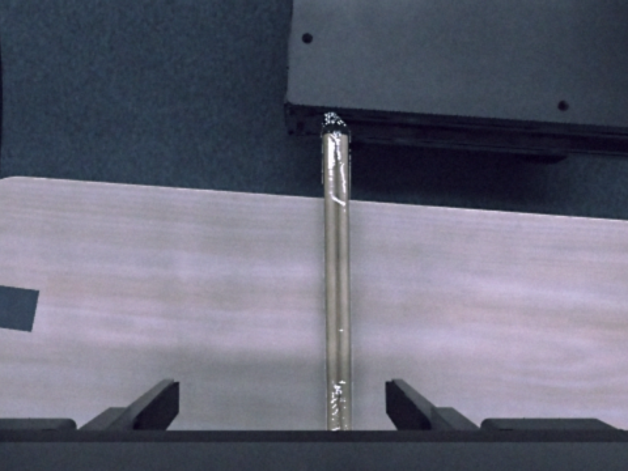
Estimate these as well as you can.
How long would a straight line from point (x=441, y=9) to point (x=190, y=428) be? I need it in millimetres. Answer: roughly 392 millimeters
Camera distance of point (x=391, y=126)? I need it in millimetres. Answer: roughly 489 millimeters
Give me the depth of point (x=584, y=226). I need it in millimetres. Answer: roughly 197 millimeters
